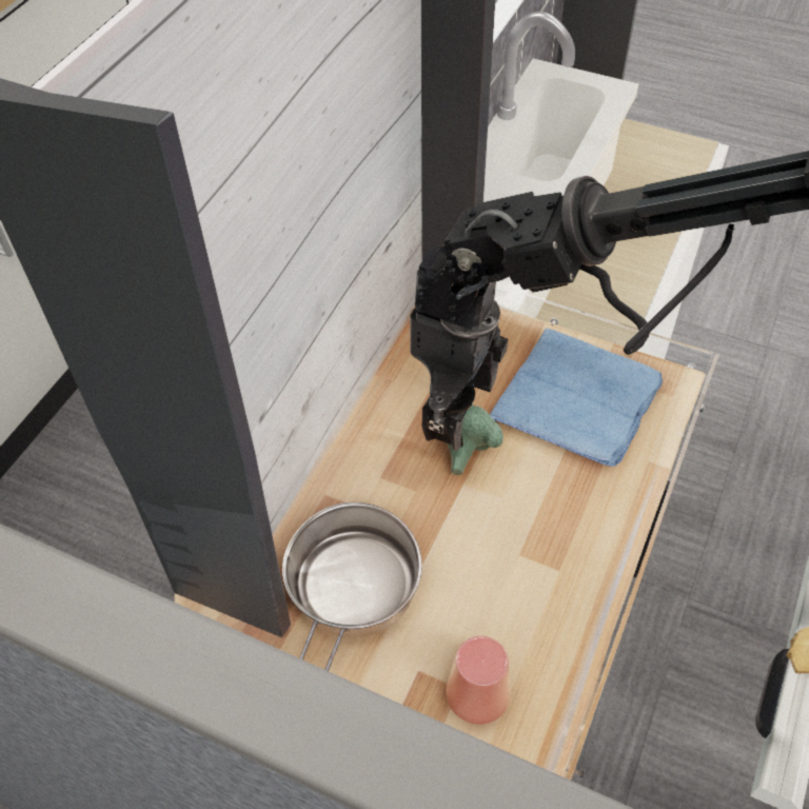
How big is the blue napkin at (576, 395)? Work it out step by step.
Physical size ≈ 10.5 cm
Edge pixels: (518, 371), (640, 421)
Apparent size = sqrt((640 - 518)^2 + (421 - 371)^2) = 132 px
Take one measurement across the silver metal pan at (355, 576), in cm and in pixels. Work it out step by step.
Physical size ≈ 9.5 cm
Edge pixels: (298, 608), (409, 529)
Apparent size = sqrt((409 - 298)^2 + (608 - 529)^2) = 136 px
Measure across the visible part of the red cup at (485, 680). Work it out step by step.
Physical size ≈ 4.1 cm
Edge pixels: (447, 680), (509, 680)
Apparent size = 509 - 447 = 62 px
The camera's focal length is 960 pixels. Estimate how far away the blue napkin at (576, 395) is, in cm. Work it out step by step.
Distance = focal length * physical size / apparent size = 960 * 10.5 / 132 = 76.4 cm
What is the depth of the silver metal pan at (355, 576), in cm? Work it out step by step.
Distance = focal length * physical size / apparent size = 960 * 9.5 / 136 = 67.1 cm
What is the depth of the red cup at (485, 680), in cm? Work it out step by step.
Distance = focal length * physical size / apparent size = 960 * 4.1 / 62 = 63.5 cm
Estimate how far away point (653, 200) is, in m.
0.49
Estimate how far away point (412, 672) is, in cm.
64.1
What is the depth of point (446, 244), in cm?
56.6
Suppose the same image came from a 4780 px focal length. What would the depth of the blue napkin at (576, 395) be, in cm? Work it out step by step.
Distance = focal length * physical size / apparent size = 4780 * 10.5 / 132 = 380.2 cm
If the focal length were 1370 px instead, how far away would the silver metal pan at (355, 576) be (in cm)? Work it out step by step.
Distance = focal length * physical size / apparent size = 1370 * 9.5 / 136 = 95.7 cm
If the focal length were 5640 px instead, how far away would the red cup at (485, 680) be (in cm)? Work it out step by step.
Distance = focal length * physical size / apparent size = 5640 * 4.1 / 62 = 373.0 cm
